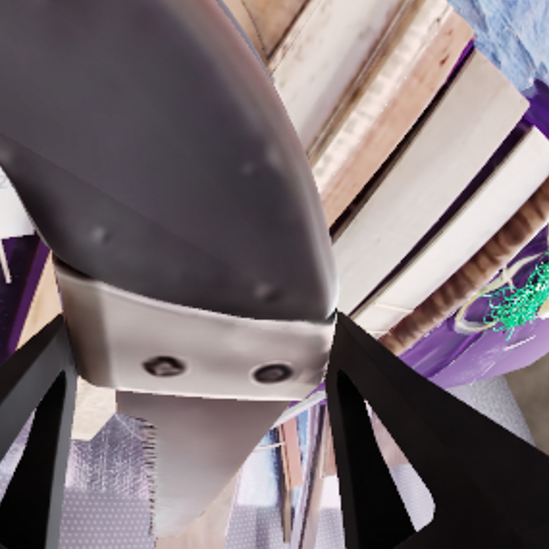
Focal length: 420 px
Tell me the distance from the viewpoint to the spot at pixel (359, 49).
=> Judging by eye, the spot at pixel (359, 49) is 17.4 cm from the camera.
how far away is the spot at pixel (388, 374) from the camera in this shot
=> From where the picture was taken, the spot at pixel (388, 374) is about 7.8 cm away.
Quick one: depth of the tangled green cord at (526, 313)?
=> Seen from the camera, the tangled green cord at (526, 313) lies at a depth of 50.7 cm.
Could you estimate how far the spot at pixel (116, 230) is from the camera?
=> Measured from the camera, the spot at pixel (116, 230) is 6.2 cm away.
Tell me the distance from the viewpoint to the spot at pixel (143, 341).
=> Seen from the camera, the spot at pixel (143, 341) lies at a depth of 8.8 cm.
